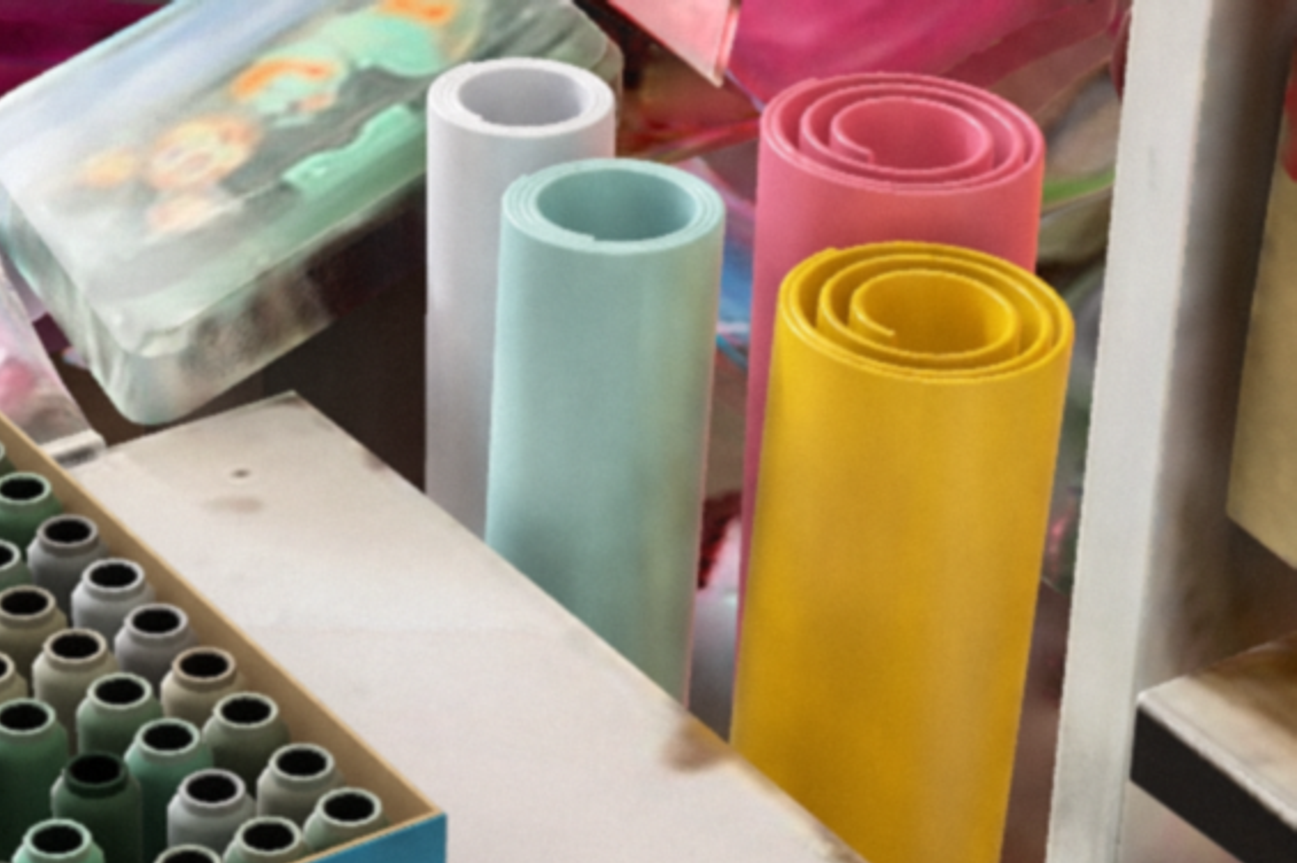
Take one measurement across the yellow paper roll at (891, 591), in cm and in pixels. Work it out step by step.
True size ≈ 6.3 cm
Edges: (748, 571), (1034, 611)
Apparent size = sqrt((1034 - 748)^2 + (611 - 571)^2) = 289 px
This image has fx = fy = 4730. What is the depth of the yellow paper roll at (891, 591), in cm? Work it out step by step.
Distance from the camera = focal length * true size / apparent size = 4730 * 6.3 / 289 = 103.1 cm
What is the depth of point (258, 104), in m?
1.147
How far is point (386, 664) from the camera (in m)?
1.009
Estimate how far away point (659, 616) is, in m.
1.066
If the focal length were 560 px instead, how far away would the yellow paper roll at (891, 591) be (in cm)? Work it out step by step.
Distance from the camera = focal length * true size / apparent size = 560 * 6.3 / 289 = 12.2 cm
